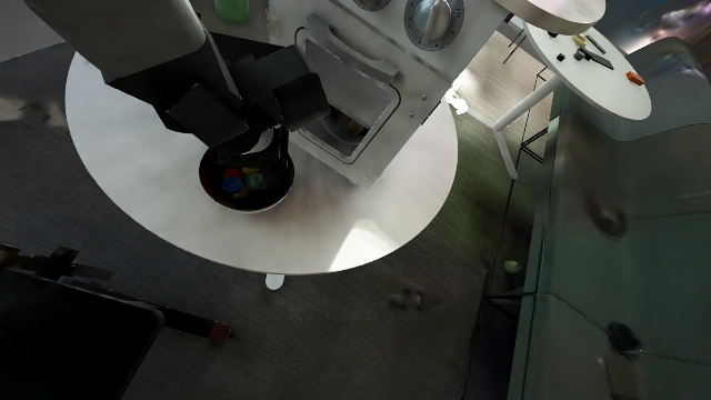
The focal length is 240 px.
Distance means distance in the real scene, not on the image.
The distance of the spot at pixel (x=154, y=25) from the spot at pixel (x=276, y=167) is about 24.1 cm.
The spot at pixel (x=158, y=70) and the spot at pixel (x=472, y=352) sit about 164.8 cm from each other.
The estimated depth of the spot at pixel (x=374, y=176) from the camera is 48.0 cm.
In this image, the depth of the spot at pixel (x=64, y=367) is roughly 28.1 cm.
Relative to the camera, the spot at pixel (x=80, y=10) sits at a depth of 10.1 cm.
